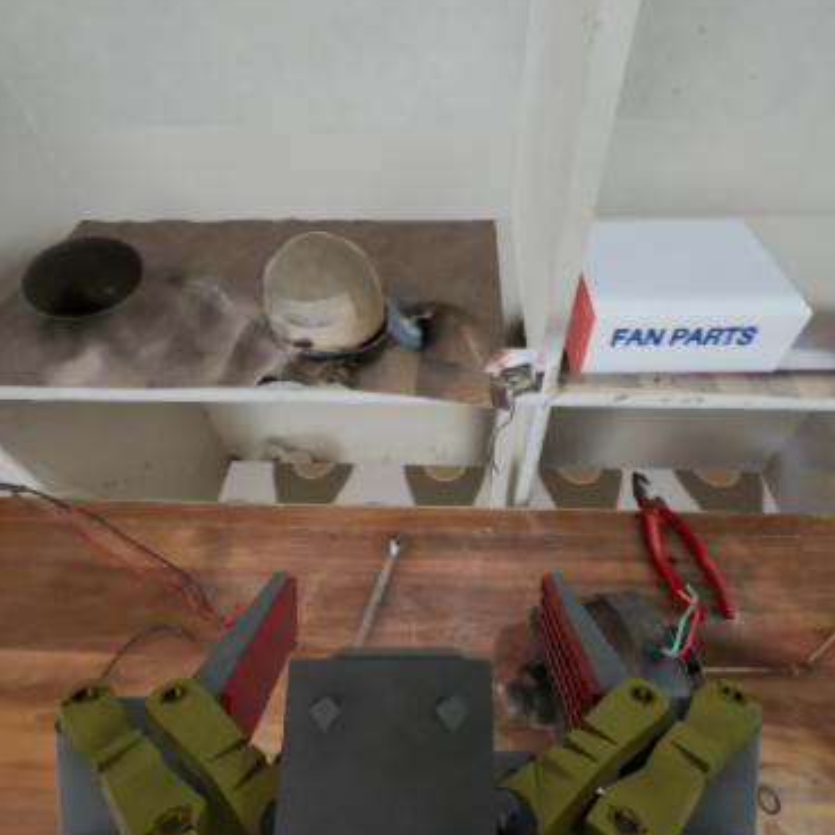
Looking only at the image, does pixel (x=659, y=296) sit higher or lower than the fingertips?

In the image, pixel (x=659, y=296) appears higher than the fingertips.

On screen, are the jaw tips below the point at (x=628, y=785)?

No.

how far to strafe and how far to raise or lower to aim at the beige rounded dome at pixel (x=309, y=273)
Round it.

Shift 10 cm left and 14 cm up.

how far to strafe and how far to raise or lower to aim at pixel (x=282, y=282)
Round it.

Shift 13 cm left and 13 cm up.

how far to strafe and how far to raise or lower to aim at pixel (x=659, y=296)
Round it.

Shift 21 cm right and 12 cm up.

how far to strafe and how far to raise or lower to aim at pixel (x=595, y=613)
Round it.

Shift 14 cm right and 14 cm down.

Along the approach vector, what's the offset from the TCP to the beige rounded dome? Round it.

26 cm along the approach axis.

